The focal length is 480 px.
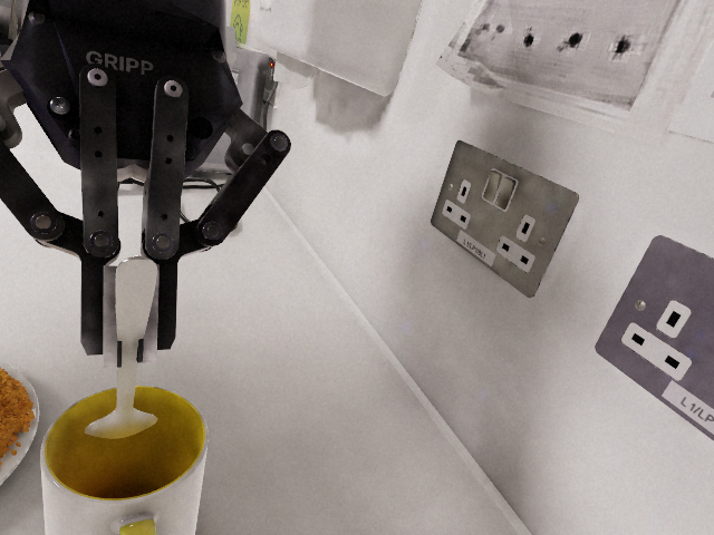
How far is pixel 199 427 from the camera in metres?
0.276

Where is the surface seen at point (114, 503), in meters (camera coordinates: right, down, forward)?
(-0.114, 0.110, 0.219)

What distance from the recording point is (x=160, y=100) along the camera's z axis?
0.570 ft

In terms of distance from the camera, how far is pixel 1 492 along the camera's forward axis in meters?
0.302

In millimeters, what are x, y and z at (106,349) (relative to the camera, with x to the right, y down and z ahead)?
(-89, 29, 166)

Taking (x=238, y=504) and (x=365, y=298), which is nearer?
(x=238, y=504)

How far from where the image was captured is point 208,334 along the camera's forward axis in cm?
50.4

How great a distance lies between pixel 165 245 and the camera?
6.88 inches

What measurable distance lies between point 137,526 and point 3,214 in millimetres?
589

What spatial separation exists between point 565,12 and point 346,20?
22.5 centimetres

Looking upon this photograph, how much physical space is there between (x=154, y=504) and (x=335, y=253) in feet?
1.576

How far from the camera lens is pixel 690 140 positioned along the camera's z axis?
28.2 cm

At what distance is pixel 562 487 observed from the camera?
35.2cm

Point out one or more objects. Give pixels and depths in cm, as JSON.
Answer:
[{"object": "silver spoon", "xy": [137, 300], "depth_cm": 15.6}, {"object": "socket", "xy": [634, 336], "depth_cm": 30.7}, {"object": "plate", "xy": [1, 453], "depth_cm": 31.1}]

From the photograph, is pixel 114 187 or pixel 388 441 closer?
pixel 114 187

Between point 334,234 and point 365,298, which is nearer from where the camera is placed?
point 365,298

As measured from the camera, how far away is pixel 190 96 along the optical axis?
18.9cm

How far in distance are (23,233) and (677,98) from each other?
0.689 meters
